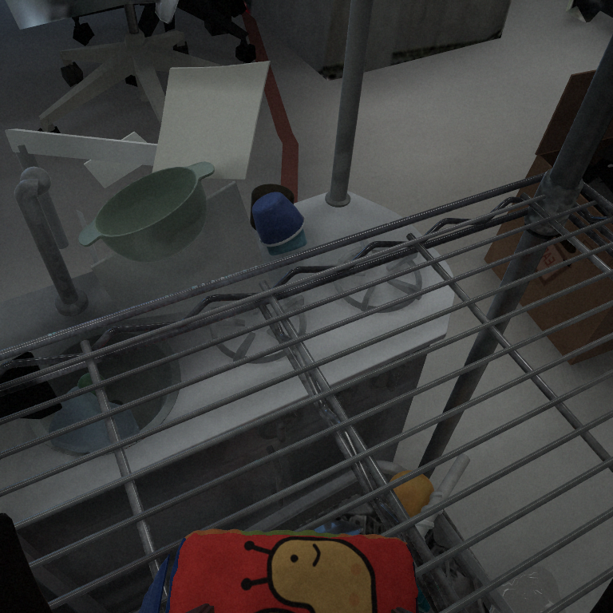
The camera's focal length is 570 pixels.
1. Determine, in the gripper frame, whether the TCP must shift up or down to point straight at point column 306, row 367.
down
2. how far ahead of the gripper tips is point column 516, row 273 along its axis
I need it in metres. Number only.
0.370
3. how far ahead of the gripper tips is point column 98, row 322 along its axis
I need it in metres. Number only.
0.203
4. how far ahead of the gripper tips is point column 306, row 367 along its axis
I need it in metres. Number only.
0.184
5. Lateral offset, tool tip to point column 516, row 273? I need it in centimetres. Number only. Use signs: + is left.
-18.7
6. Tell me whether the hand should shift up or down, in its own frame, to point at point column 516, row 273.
down
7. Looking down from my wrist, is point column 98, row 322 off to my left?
Yes.
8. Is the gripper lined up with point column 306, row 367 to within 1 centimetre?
No.
